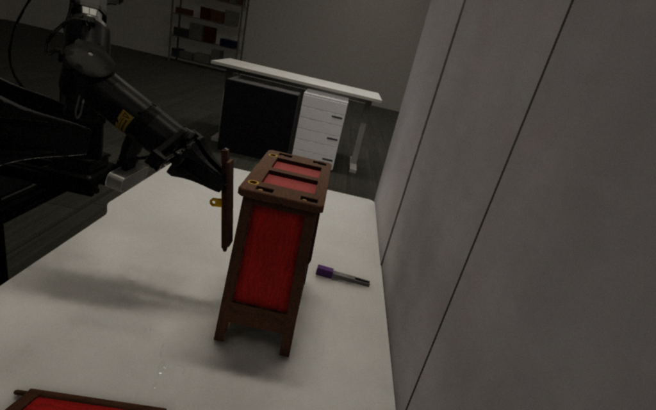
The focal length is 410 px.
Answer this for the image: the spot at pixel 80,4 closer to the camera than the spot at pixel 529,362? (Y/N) N
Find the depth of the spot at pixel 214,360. 0.543 metres.
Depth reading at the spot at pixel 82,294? Close to 0.602 metres.
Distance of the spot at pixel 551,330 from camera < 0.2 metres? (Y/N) N
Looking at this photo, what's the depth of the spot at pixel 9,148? Somewhere near 0.295 metres.
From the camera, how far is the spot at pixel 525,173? 0.332 metres or so.
